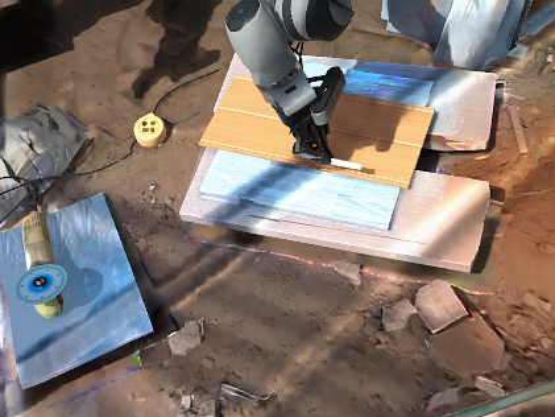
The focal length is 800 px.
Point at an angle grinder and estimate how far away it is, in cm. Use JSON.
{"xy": [49, 298], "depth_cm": 148.6}
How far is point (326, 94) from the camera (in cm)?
140.7
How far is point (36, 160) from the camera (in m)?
1.791
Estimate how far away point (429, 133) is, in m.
1.672
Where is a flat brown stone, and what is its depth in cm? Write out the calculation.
Position in the image: (472, 354)
Opposite edges: (439, 365), (498, 335)
Span in the image = sqrt((498 - 439)^2 + (365 - 335)^2) = 66 px
Real span ≈ 12.4 cm
Distance from the camera = focal length * real span / span in the image = 800 * 12.4 / 66 = 150.3 cm
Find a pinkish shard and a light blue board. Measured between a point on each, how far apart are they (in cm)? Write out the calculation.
Pinkish shard: at (444, 300), depth ≈ 150.0 cm
Light blue board: at (282, 186), depth ≈ 162.3 cm
Offset across the image ≈ 37.2 cm
Depth offset = 162.3 - 150.0 = 12.3 cm
Total distance = sqrt(offset across the image^2 + depth offset^2) = sqrt(37.2^2 + 12.3^2) = 39.2 cm
